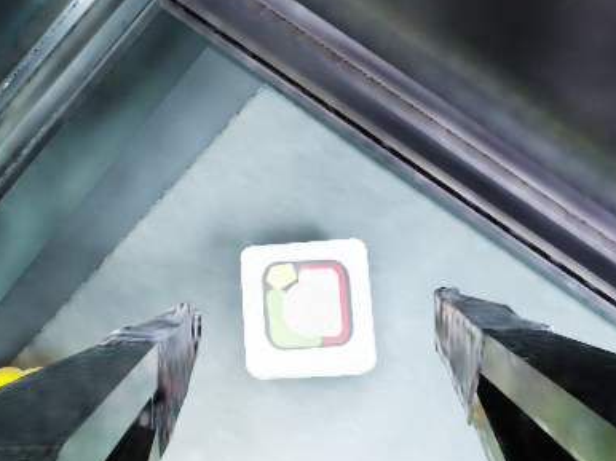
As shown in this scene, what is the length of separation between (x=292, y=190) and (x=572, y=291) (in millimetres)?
97

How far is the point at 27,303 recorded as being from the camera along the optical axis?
208 mm

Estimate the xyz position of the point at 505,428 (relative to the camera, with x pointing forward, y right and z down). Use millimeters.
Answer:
(126, 39, 39)

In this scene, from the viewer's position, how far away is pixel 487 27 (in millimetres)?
173

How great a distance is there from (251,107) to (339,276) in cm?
7.0

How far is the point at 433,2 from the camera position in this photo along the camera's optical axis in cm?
17.8

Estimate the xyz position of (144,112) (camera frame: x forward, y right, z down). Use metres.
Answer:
(0.226, -0.056, -0.039)

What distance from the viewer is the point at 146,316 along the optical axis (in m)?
0.206

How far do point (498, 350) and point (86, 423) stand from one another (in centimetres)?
7.3

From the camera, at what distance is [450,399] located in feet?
0.666

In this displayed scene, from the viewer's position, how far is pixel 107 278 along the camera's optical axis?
0.208 metres

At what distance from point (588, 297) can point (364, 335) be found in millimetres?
79

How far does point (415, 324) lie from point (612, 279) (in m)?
0.060

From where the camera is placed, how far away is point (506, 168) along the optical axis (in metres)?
0.204

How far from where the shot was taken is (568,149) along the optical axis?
0.658ft

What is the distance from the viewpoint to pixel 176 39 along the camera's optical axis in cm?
23.3

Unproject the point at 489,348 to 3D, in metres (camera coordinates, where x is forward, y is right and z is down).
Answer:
(0.125, 0.035, 0.023)
